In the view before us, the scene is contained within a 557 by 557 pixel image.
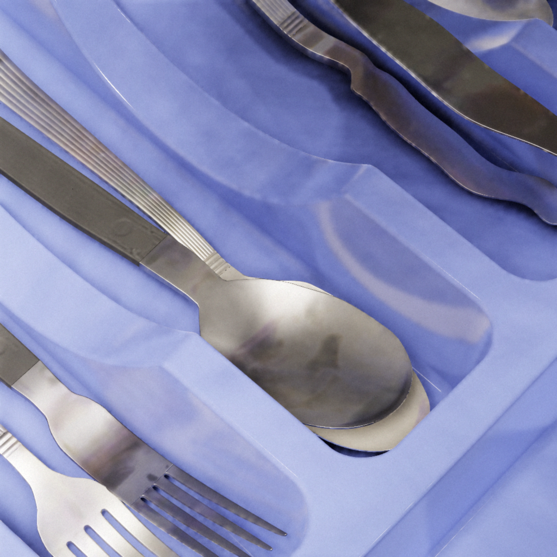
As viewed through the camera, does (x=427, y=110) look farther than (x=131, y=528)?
Yes

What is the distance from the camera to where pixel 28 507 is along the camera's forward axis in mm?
498

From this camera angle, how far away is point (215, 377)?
46.9 centimetres

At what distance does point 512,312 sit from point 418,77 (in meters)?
0.063

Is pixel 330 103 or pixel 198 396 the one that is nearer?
pixel 198 396

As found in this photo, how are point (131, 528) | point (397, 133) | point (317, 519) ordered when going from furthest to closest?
point (397, 133)
point (131, 528)
point (317, 519)

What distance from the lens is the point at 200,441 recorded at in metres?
0.482

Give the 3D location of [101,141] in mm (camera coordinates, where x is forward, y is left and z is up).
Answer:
(552, 50, 39)

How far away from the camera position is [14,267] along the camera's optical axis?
524 mm

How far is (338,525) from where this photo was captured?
45.2cm

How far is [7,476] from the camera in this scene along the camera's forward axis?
0.502 meters

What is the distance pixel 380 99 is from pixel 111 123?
7.8cm

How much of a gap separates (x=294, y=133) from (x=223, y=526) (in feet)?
0.426

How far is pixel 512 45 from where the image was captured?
523mm

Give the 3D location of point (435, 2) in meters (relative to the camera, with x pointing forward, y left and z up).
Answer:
(0.575, -0.047, 0.082)

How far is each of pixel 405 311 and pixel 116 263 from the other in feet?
0.271

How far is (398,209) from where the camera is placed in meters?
0.495
